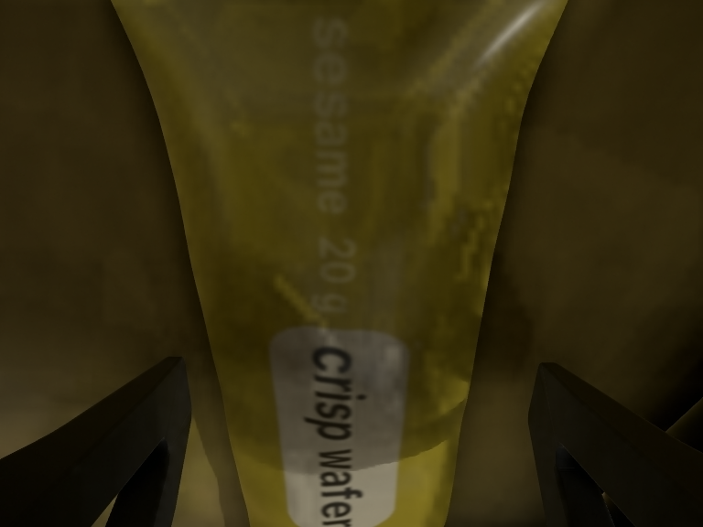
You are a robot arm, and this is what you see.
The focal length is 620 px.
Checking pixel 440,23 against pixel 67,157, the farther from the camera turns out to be pixel 67,157.
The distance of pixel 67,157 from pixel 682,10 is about 83 millimetres.
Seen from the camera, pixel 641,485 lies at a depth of 74 millimetres.
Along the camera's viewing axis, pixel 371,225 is 77 millimetres out.
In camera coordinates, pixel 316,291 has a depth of 84 millimetres.
